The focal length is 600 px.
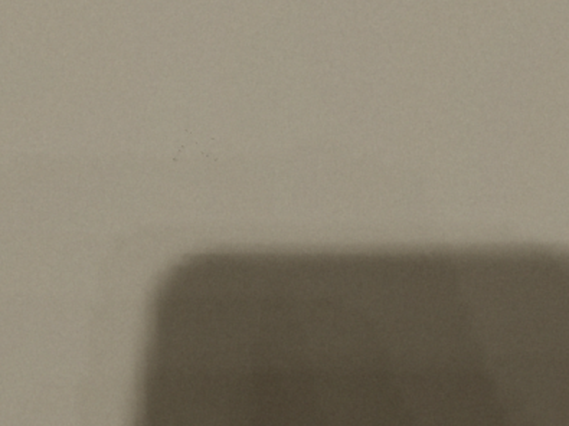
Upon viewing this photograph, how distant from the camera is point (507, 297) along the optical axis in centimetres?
3.4

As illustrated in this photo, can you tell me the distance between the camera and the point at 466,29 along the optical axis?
0.045 meters

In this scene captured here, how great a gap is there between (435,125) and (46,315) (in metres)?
0.026

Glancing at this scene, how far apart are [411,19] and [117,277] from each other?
0.029 m

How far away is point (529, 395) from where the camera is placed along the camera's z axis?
0.102 feet

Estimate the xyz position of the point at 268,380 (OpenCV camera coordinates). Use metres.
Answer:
(-0.001, 0.008, 0.029)

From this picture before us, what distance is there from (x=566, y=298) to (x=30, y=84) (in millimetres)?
33

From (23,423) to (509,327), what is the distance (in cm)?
2.4

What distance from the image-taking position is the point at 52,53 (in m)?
0.038

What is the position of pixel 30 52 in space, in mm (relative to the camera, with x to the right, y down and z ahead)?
(-17, -11, 38)

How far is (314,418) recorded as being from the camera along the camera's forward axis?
0.029 m

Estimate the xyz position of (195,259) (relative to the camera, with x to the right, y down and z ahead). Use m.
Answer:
(-0.005, 0.002, 0.032)

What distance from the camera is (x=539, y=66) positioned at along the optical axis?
4.4 cm

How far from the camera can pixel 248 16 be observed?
43mm

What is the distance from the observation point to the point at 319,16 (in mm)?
44

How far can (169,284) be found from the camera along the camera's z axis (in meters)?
0.031

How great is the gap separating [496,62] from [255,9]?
0.017 metres
